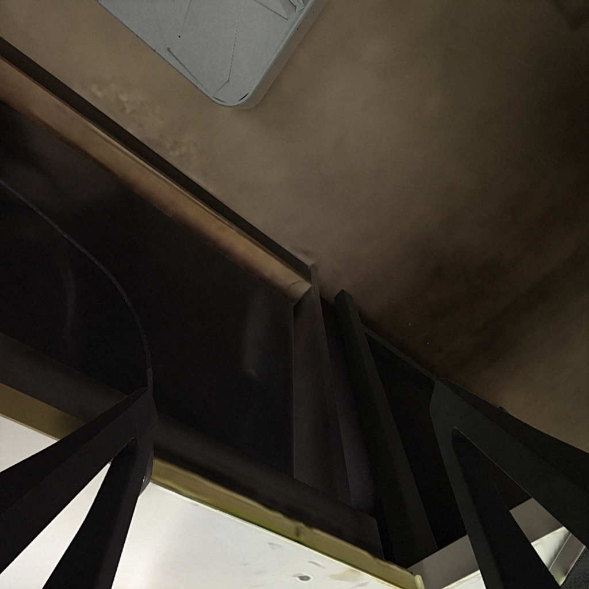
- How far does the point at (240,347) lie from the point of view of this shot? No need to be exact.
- 22 in
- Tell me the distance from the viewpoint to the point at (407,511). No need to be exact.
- 17 in
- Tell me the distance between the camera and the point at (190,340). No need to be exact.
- 19 in
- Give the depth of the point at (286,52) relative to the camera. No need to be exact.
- 24 in
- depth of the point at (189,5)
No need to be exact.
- 20 in
